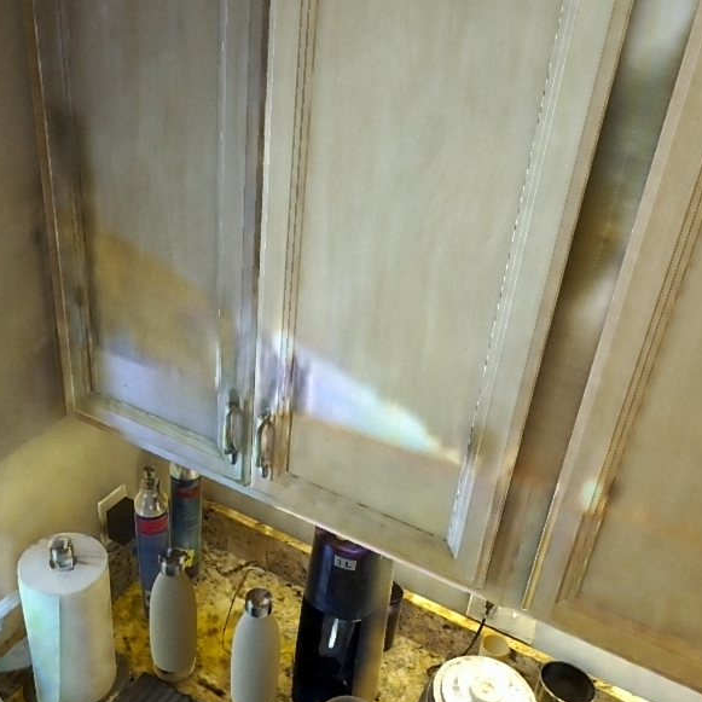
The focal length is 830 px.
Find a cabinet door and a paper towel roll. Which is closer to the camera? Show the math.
Cabinet door: at (430, 330), depth ≈ 93.3 cm
Paper towel roll: at (71, 626), depth ≈ 132.0 cm
Depths: 93.3 < 132.0
Answer: cabinet door
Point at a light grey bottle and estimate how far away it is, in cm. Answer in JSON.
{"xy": [260, 691], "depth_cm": 139.3}
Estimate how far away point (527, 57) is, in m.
0.75
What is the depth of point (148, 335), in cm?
117.6
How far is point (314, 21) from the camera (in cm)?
83.9
